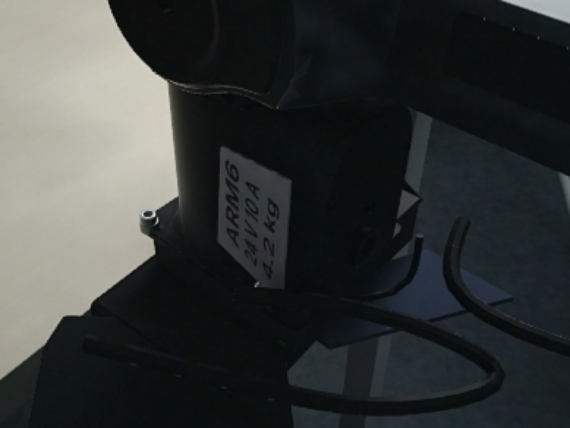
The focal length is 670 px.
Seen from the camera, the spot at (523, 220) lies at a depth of 1527mm.
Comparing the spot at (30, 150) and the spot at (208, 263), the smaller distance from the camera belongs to the spot at (208, 263).
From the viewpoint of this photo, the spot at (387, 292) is 283mm away.
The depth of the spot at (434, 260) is 326mm.
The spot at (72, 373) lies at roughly 274mm from the camera.
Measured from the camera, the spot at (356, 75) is 199mm away.
